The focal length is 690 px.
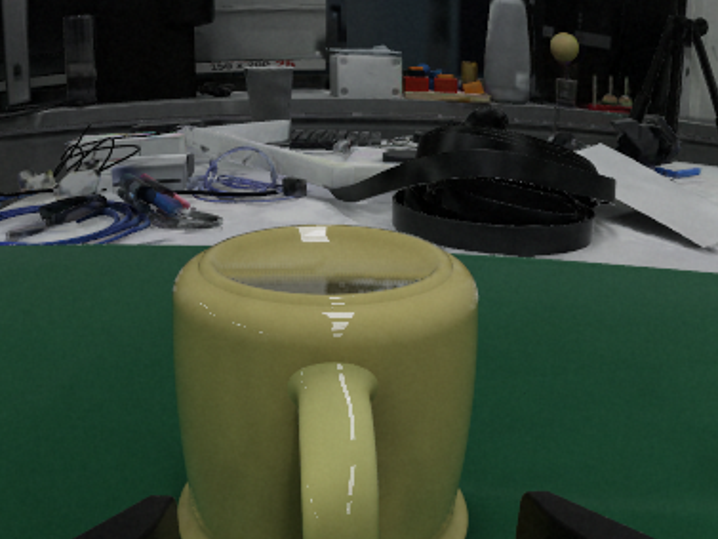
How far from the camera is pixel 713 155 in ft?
5.673

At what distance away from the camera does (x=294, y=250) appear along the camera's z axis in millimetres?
202

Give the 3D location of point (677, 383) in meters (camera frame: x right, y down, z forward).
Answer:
(0.158, 0.052, 0.313)

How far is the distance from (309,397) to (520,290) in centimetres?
30.8

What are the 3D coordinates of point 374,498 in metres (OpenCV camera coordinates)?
(0.003, 0.046, 0.134)

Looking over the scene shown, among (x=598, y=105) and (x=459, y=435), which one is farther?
(x=598, y=105)

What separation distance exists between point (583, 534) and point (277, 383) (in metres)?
0.088

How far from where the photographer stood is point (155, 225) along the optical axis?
0.665 m

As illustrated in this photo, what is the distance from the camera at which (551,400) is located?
0.969 feet

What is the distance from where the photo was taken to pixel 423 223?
0.620 metres

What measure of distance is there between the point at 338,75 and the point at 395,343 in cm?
148.6

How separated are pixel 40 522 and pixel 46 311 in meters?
0.208

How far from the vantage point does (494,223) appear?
2.001ft

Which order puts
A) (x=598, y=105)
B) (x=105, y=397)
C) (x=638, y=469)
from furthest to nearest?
(x=598, y=105), (x=105, y=397), (x=638, y=469)

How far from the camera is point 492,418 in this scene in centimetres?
28.1

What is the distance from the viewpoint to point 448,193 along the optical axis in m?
0.654

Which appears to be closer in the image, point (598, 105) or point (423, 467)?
point (423, 467)
